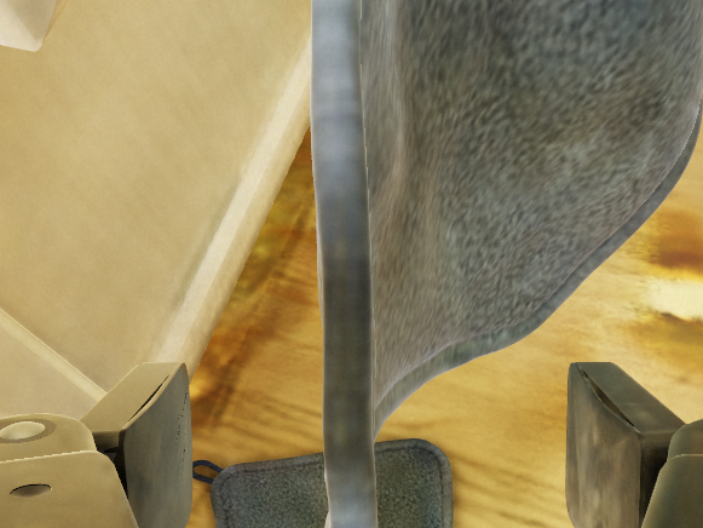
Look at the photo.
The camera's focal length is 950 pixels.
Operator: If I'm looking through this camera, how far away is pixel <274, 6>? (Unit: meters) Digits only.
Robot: 0.730
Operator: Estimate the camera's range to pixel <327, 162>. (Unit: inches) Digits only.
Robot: 4.1
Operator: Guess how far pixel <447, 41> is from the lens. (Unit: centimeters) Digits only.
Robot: 16.3
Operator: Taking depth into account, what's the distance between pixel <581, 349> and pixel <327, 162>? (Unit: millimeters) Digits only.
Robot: 756
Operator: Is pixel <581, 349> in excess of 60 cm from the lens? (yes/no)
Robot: Yes.
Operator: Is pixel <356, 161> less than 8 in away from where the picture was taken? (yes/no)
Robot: Yes.
